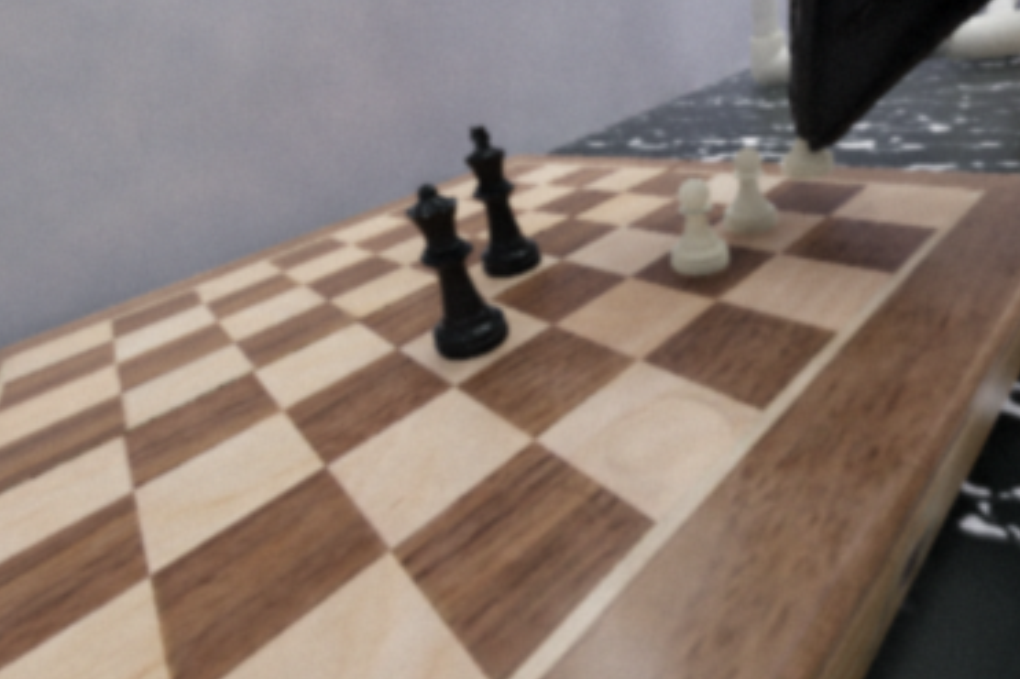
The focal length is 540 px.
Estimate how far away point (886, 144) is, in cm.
30.7
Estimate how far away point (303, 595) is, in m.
0.080
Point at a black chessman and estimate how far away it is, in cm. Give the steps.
Position in the image: (463, 323)
Opposite edges: (433, 184), (476, 356)
Apparent span = sqrt((476 - 433)^2 + (356 - 184)^2) = 177 px
Actual span ≈ 4.2 cm
Depth = focal length * actual span / apparent span = 540 * 4.2 / 177 = 12.8 cm
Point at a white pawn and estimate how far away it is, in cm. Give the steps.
Position in the image: (743, 213)
Opposite edges: (750, 148), (750, 233)
Apparent span = 233 - 148 = 85 px
Actual span ≈ 2.5 cm
Depth = focal length * actual span / apparent span = 540 * 2.5 / 85 = 15.9 cm
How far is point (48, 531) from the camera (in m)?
0.104
